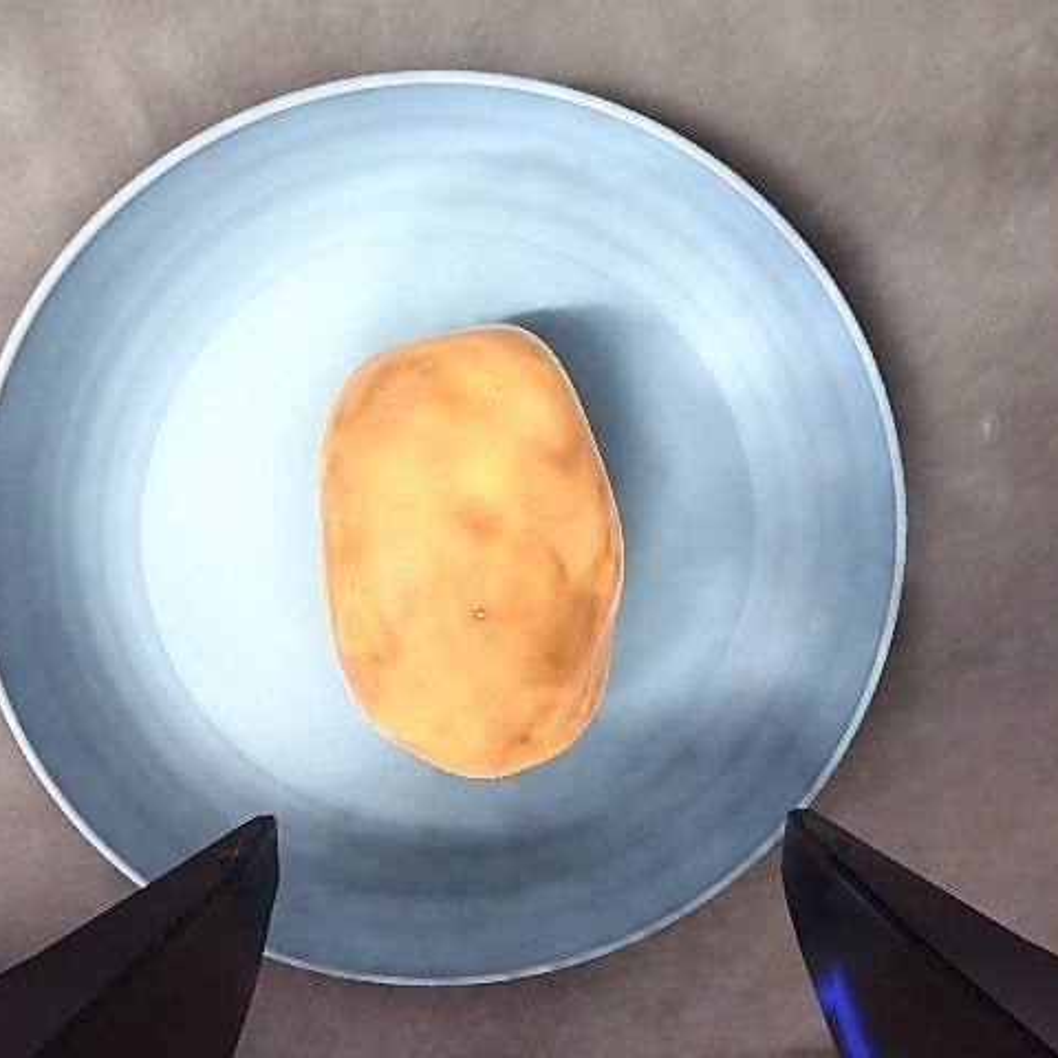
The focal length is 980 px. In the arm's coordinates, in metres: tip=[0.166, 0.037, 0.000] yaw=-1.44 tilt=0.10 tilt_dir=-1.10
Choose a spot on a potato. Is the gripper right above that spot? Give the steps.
Potato: pixel (479, 558)
Going straight down, the gripper lands at: (501, 692)
Error right in the picture ~ -0.005 m
Error up in the picture ~ 0.027 m
Picture right, in the arm's axes = (cos(yaw), sin(yaw)) = (cos(-1.44), sin(-1.44)) = (0.130, -0.991)
Picture up, in the arm's axes = (-sin(yaw), cos(yaw)) = (0.991, 0.130)
Move = error right * picture right + error up * picture up = -0.005 * (0.130, -0.991) + 0.027 * (0.991, 0.130) = (0.026, 0.008) m
New position = tip + move = (0.166, 0.037) + (0.026, 0.008) = (0.192, 0.045) m
Distance to move = sqrt(0.026**2 + 0.008**2) = 0.027 m
Lined up (within 0.02 m)? 0.027 >= 0.02, so no
